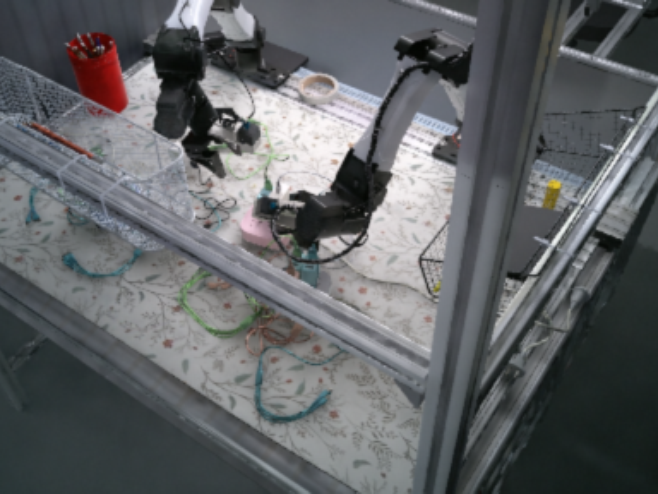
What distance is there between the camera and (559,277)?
89.1 centimetres

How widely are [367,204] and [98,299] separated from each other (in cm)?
52.1

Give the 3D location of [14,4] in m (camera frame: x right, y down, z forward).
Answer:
(-0.653, -0.504, 1.533)

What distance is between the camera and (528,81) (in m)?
0.434

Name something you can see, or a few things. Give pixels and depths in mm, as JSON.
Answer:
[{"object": "green cable", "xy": [252, 318], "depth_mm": 1283}, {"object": "teal cable", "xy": [259, 379], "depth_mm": 1220}, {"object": "orange cable", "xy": [297, 331], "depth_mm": 1277}]

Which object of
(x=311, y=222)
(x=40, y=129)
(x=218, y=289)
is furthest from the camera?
(x=218, y=289)

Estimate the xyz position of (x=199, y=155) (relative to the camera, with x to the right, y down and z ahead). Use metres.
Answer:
(-0.237, -0.168, 1.365)

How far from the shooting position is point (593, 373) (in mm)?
2132

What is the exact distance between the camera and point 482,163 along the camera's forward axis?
1.667ft

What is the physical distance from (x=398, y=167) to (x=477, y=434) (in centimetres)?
61.6

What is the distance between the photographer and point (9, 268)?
140.0cm

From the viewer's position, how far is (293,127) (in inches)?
65.85

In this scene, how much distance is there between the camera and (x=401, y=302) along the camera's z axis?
4.405ft

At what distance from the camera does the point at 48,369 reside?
7.024 feet

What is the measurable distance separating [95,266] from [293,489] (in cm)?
57.9

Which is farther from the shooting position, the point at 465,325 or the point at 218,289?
the point at 218,289

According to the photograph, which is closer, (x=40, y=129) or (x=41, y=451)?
(x=40, y=129)

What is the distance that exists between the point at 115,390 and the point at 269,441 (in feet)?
3.491
